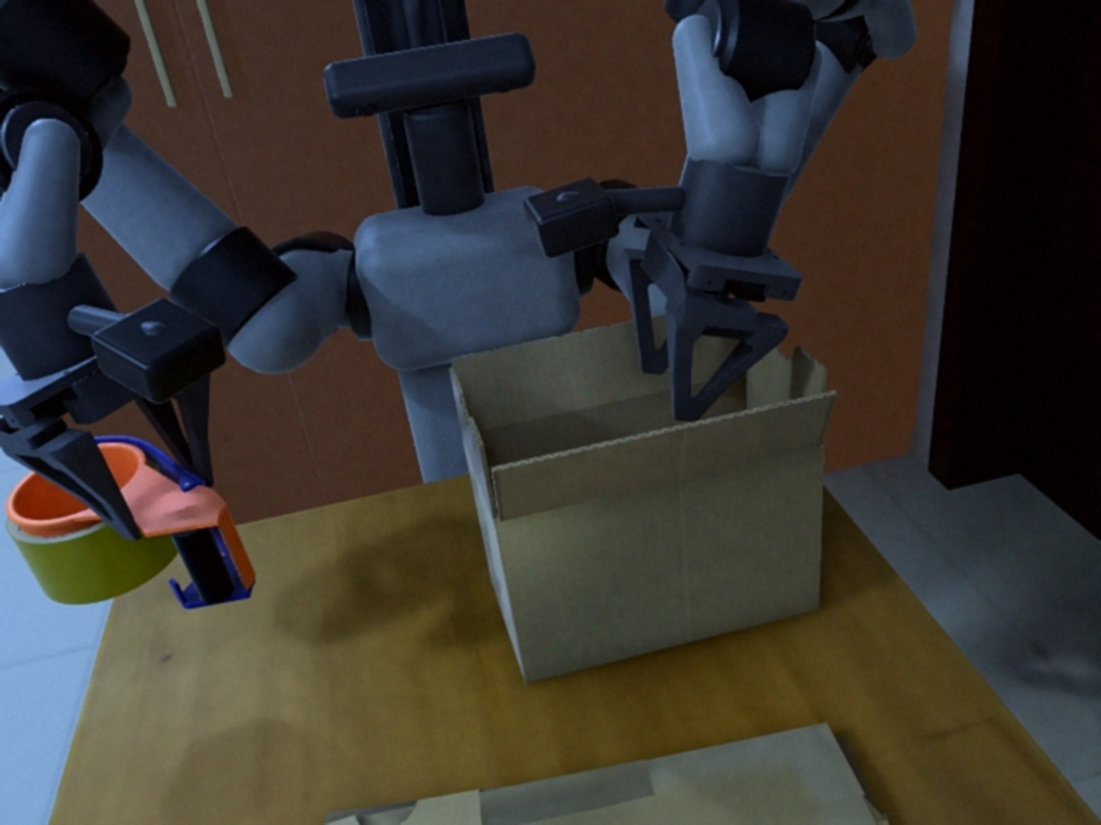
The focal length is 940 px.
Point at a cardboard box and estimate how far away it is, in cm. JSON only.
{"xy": [604, 503], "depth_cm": 53.6}
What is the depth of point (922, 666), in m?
0.57
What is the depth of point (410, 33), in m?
0.87
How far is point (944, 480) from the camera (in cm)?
191.2
